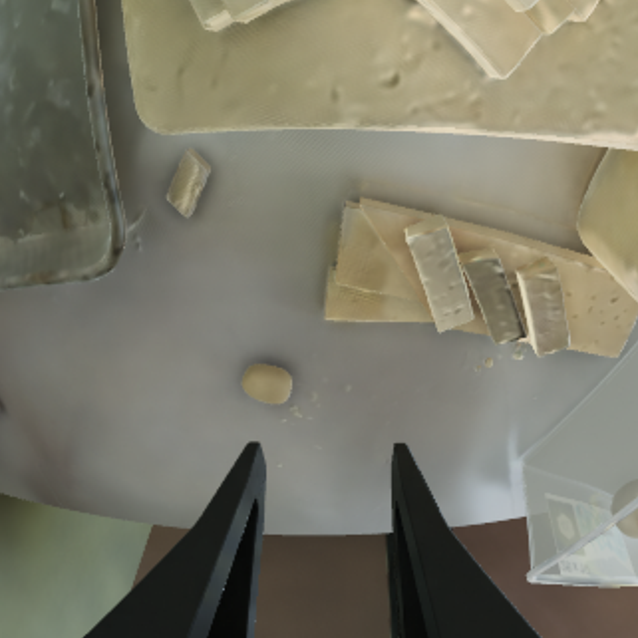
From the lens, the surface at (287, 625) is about 73.0cm away.
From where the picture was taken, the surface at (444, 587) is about 6.9cm away.
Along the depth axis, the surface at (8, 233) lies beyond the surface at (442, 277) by 3.2cm.
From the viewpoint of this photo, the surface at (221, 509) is 9.1cm away.
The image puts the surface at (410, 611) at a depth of 9.6cm.
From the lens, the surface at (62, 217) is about 21.5cm away.
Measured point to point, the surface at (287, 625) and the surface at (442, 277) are 82.2cm apart.
